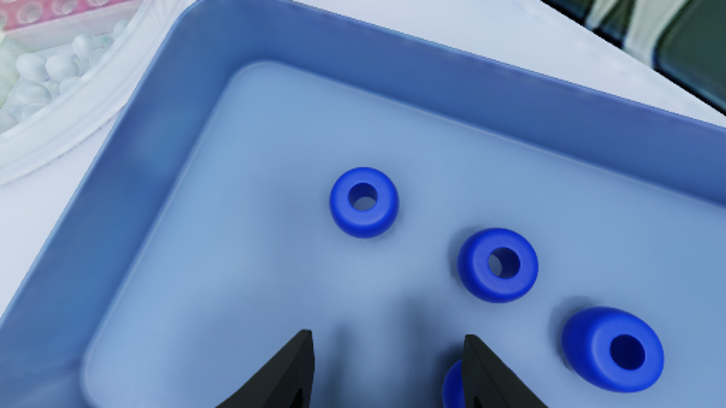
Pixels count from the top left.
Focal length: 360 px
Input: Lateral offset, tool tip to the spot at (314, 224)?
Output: About 3.2 cm left.
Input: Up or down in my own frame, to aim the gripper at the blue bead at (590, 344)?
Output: You'd move down.
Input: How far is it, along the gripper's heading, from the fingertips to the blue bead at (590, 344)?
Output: 1.9 cm forward.
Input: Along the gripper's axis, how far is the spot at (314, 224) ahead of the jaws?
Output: Approx. 6.1 cm.
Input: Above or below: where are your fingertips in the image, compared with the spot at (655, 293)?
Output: In the image, the fingertips are below the spot at (655, 293).
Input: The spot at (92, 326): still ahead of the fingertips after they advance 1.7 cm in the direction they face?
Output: yes
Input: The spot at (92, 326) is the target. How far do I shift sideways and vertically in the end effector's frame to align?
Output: To center the spot at (92, 326) on the tool axis, the gripper moves 12.0 cm left and 2.7 cm down.
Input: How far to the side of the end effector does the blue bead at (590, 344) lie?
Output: It comes to 6.8 cm right.
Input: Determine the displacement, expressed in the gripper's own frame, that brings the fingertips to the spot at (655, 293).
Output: Shift 10.5 cm right, 1.1 cm down and 4.6 cm forward.
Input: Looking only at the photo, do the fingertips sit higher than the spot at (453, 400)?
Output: Yes.
